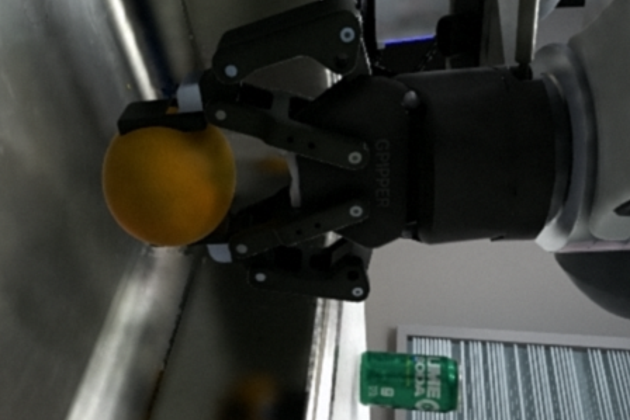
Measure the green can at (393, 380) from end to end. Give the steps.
Physical span ≈ 10.6 cm
Opposite edges: (354, 378), (461, 385)
Apparent span = √((461 − 354)² + (385 − 378)²) = 107 px
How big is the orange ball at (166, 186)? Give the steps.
Physical span ≈ 5.7 cm
Opposite edges: (103, 191), (235, 181)
Apparent span = √((235 − 103)² + (191 − 181)²) = 132 px
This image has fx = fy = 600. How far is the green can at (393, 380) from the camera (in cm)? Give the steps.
Depth = focal length × physical span ÷ apparent span = 600 × 10.6 ÷ 107 = 59.4 cm
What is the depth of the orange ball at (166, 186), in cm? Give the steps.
Depth = focal length × physical span ÷ apparent span = 600 × 5.7 ÷ 132 = 25.9 cm
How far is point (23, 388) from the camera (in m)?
0.28
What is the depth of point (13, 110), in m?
0.27
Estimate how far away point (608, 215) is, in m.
0.21
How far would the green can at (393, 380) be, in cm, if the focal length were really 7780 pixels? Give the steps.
Depth = focal length × physical span ÷ apparent span = 7780 × 10.6 ÷ 107 = 770.7 cm
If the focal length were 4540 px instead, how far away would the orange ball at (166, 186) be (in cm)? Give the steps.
Depth = focal length × physical span ÷ apparent span = 4540 × 5.7 ÷ 132 = 196.0 cm
